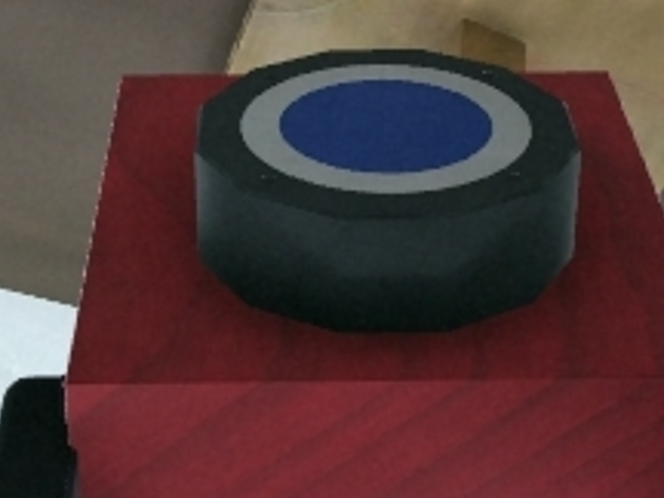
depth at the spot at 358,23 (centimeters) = 58.8
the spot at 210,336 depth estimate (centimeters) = 13.2
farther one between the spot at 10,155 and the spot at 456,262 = spot at 10,155
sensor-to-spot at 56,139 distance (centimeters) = 66.8
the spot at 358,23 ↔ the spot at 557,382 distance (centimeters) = 46.8
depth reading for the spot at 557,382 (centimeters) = 12.8
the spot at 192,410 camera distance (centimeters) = 12.8
